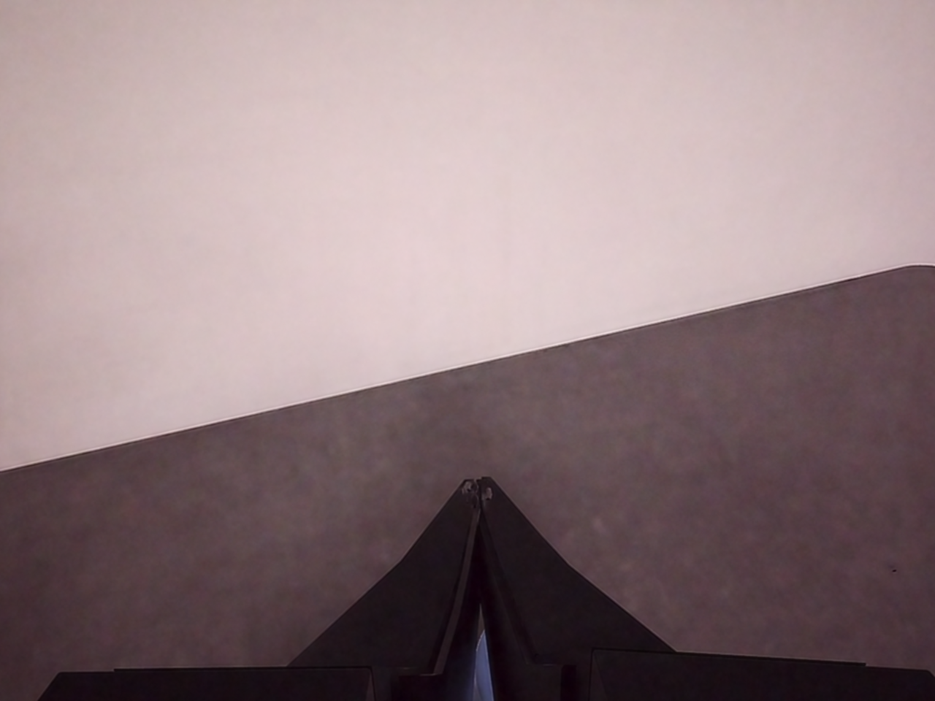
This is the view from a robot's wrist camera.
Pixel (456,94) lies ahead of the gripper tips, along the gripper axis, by 34.8 cm.
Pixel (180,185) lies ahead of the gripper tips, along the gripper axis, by 30.7 cm.
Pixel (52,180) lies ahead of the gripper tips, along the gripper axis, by 28.3 cm.
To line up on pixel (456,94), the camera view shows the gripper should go up.
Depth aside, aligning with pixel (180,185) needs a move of 19.1 cm to the left and 4.3 cm up.
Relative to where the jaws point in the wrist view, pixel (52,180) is 4.8 cm up.
